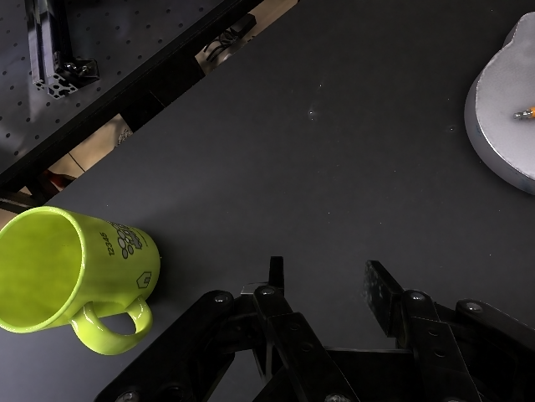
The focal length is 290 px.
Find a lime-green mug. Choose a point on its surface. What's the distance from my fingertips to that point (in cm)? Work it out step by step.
Where the fingertips would meet: pixel (322, 273), depth: about 16.5 cm
Lime-green mug: pixel (79, 281), depth: about 18.9 cm
Ahead = object depth - fingertip depth = 18.9 - 16.5 = 2.4 cm
Right of the fingertips: about -15.5 cm
Down from the fingertips: about 1.2 cm
Distance = sqrt(ahead^2 + right^2 + down^2) = sqrt(2.4^2 + (-15.5)^2 + 1.2^2) = 15.7 cm
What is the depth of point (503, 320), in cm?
10.1
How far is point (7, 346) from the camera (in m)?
0.294
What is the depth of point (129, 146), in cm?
32.6
